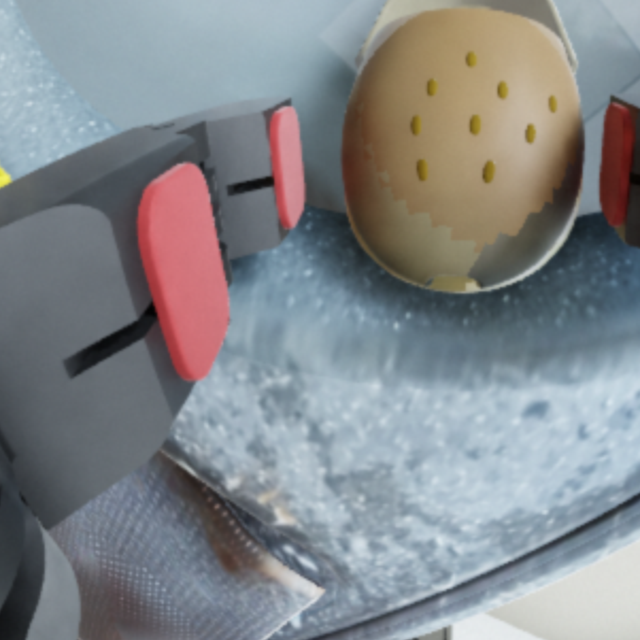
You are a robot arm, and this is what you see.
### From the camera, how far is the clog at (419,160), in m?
0.13

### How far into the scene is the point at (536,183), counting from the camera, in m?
0.13

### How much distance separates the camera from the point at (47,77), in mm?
180

